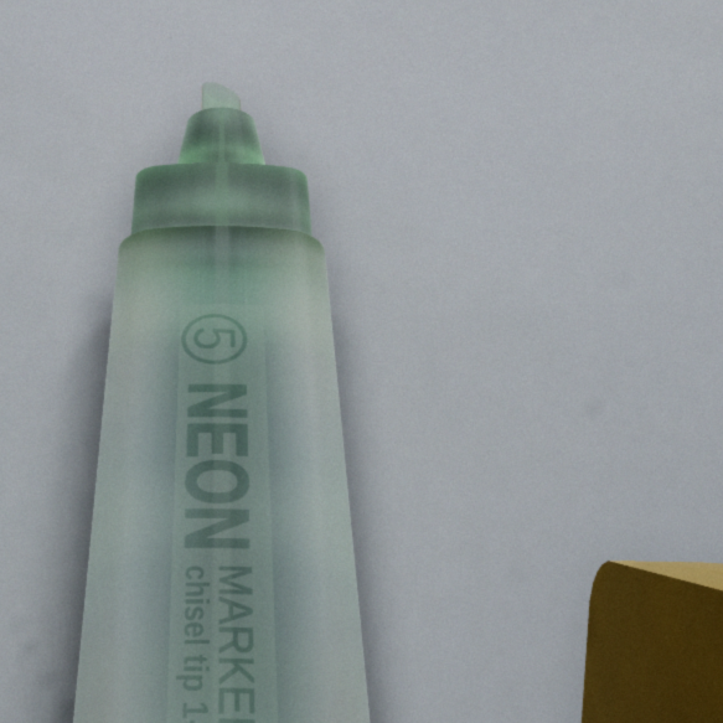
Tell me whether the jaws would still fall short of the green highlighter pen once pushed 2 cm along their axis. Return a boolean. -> True
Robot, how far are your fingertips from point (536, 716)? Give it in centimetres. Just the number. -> 5.6
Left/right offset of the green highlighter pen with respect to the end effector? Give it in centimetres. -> right by 0.6
